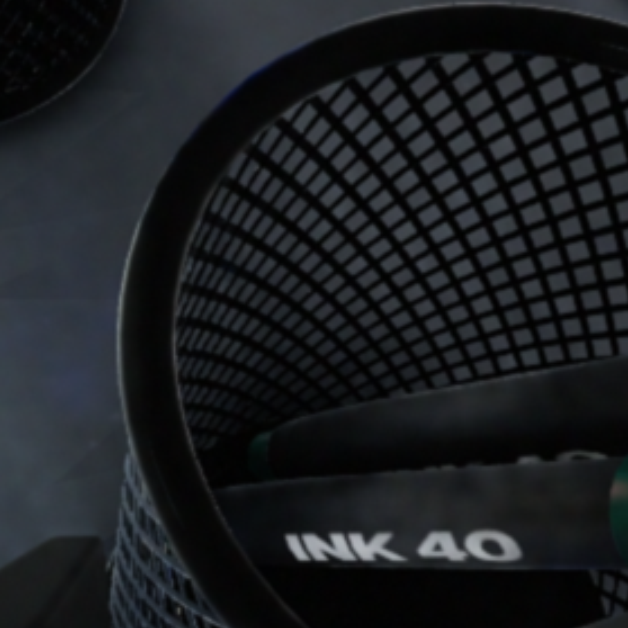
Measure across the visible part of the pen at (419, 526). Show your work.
Actual size ≈ 1.2 cm
Edge pixels: (416, 470), (422, 566)
Apparent size = √((422 - 416)² + (566 - 470)²) = 96 px
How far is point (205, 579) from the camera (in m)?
0.111
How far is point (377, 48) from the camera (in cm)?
14.1
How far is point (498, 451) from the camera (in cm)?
17.0
